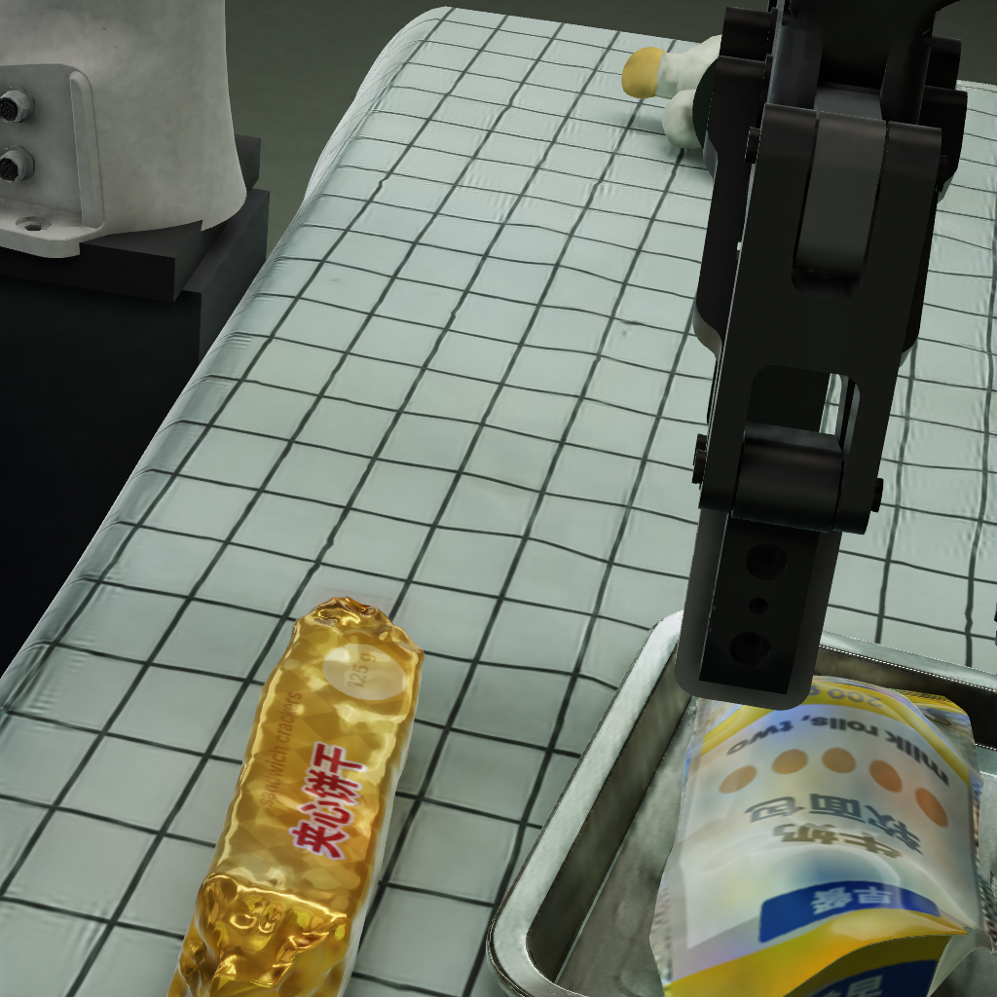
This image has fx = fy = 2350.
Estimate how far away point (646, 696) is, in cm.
82.5
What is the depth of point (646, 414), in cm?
106.3
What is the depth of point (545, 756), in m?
0.821
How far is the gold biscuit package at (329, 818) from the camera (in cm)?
73.9
